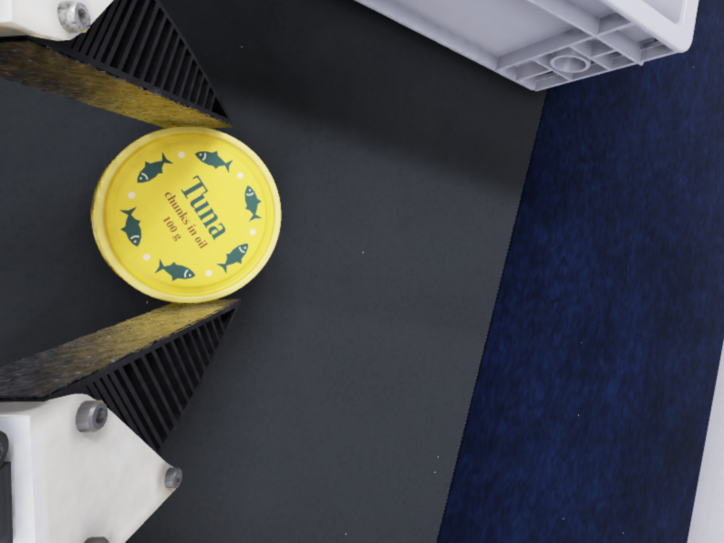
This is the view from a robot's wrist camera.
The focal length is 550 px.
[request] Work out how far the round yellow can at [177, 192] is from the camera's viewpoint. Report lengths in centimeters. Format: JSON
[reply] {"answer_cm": 21.8}
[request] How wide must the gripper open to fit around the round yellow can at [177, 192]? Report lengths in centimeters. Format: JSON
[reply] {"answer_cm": 7.1}
